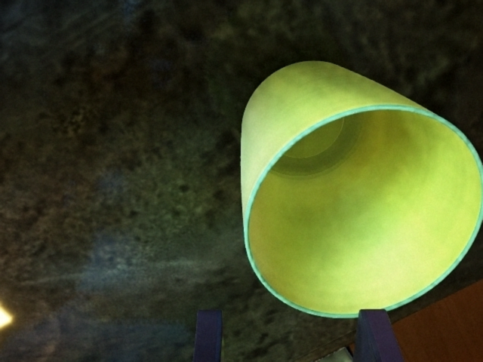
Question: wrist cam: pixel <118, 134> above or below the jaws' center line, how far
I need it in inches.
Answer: 0.6 in up

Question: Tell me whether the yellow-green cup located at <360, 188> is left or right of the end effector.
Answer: right

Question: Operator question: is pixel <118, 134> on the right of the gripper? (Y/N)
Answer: N

